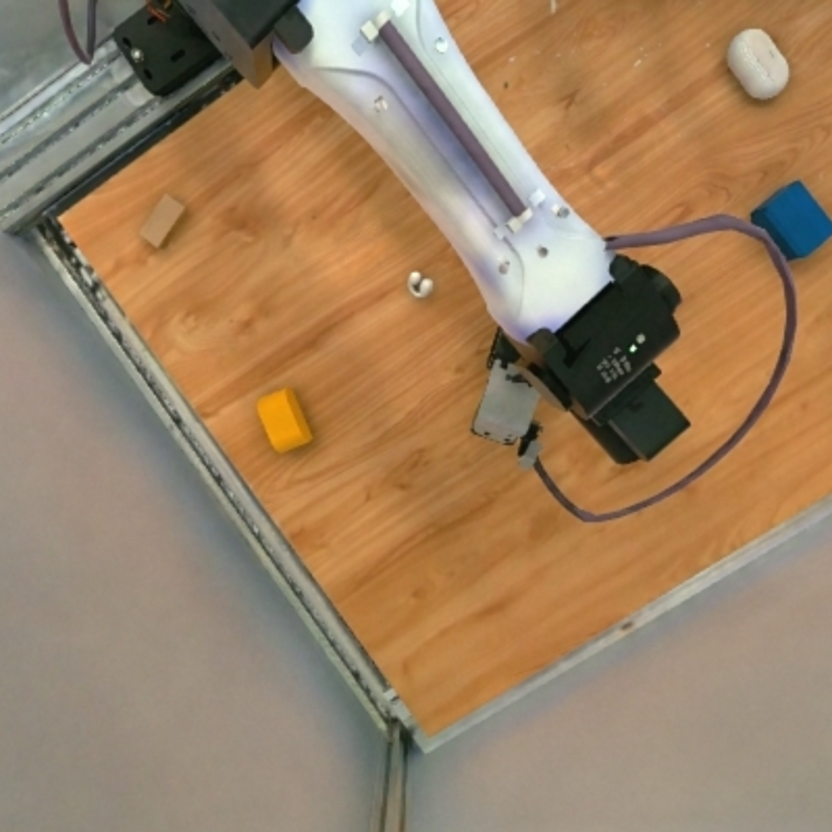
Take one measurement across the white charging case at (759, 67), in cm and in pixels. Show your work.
True size: about 6.7 cm
Edge pixels: (737, 35), (777, 92)
Size in the image = sqrt((777 - 737)^2 + (92 - 35)^2) = 70 px
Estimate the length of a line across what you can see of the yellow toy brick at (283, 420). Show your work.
True size: about 5.8 cm
Edge pixels: (272, 394), (295, 447)
Size in the image = sqrt((295 - 272)^2 + (447 - 394)^2) = 58 px
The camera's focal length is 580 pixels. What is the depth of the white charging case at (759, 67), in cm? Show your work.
Distance = focal length * true size / size in the image = 580 * 6.7 / 70 = 55.5 cm
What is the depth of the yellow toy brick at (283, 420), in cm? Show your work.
Distance = focal length * true size / size in the image = 580 * 5.8 / 58 = 58.0 cm
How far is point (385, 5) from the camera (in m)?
0.228
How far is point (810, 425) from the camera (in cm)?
62.4
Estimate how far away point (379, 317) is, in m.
0.619
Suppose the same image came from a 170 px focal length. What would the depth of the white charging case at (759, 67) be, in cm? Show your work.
Distance = focal length * true size / size in the image = 170 * 6.7 / 70 = 16.3 cm
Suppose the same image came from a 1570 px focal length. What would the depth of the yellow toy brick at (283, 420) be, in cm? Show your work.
Distance = focal length * true size / size in the image = 1570 * 5.8 / 58 = 157.0 cm
